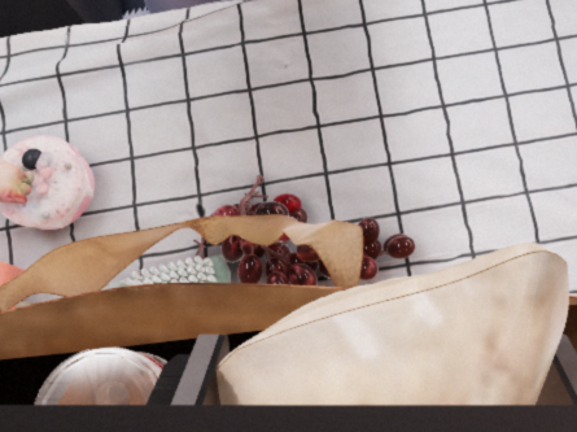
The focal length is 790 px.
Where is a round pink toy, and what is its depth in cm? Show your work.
Pixel: (21, 178)
Opposite edges: (6, 150), (78, 217)
Apparent span = √((78 - 6)² + (217 - 150)²) = 98 px
Physical span ≈ 6.9 cm
Depth = focal length · physical span / apparent span = 790 · 6.9 / 98 = 55.6 cm
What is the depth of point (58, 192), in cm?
55.2
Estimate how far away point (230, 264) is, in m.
0.573
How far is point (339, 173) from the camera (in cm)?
58.4
